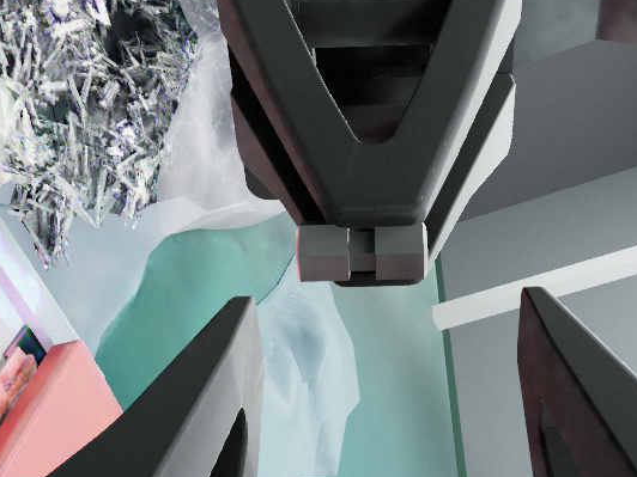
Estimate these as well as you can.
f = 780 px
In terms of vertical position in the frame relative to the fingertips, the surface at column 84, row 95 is further up.
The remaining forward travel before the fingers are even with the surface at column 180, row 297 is 30.7 centimetres.
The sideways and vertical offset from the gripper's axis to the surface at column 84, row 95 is 16.9 centimetres left and 13.4 centimetres down.
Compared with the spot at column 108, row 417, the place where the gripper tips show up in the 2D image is higher.
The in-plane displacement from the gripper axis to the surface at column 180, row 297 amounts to 12.8 centimetres left and 27.9 centimetres down.
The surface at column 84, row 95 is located 38.6 centimetres from the end effector's fingertips.
